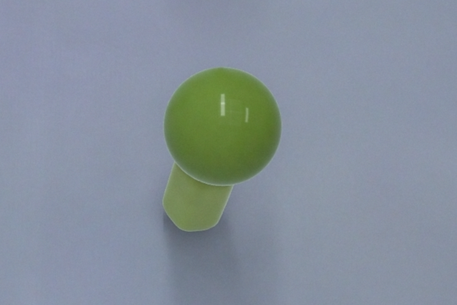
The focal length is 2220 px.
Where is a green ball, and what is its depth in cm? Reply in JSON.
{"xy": [201, 116], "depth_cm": 63.6}
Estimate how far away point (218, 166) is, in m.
0.638
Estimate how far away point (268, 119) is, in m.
0.640
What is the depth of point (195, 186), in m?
0.672
